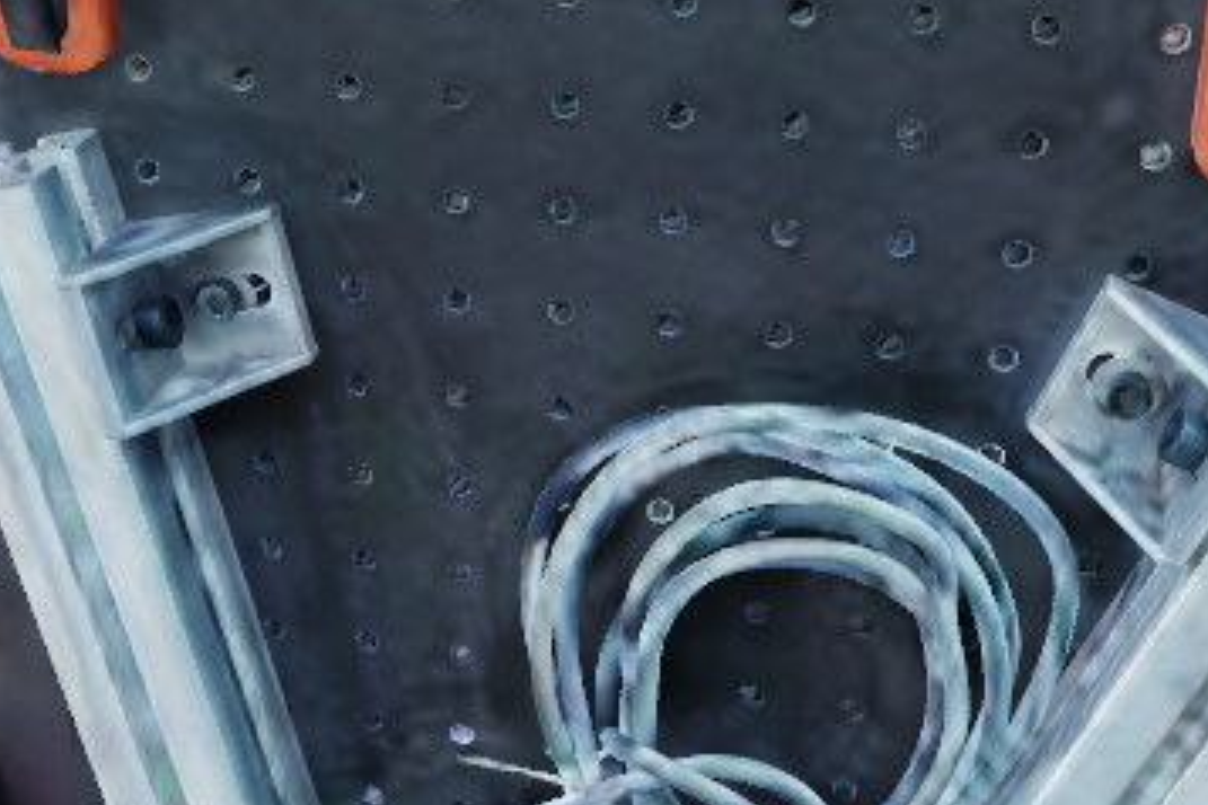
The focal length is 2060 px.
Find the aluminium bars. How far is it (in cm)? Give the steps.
Location: (197, 752)
Endpoints: (30, 608), (229, 533)
Size in pixels = √((229 − 30)² + (608 − 533)²) = 213 px
Physical size ≈ 5.3 cm
Depth = focal length × physical size / size in pixels = 2060 × 5.3 / 213 = 51.3 cm
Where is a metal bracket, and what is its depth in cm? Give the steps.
Location: (208, 272)
Endpoints: (81, 346), (297, 274)
Size in pixels = √((297 − 81)² + (346 − 274)²) = 228 px
Physical size ≈ 5.3 cm
Depth = focal length × physical size / size in pixels = 2060 × 5.3 / 228 = 47.9 cm
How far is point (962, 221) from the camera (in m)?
0.450
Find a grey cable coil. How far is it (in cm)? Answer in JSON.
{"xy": [604, 799], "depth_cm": 50.5}
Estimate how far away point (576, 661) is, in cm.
51.3
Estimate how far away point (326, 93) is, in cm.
47.0
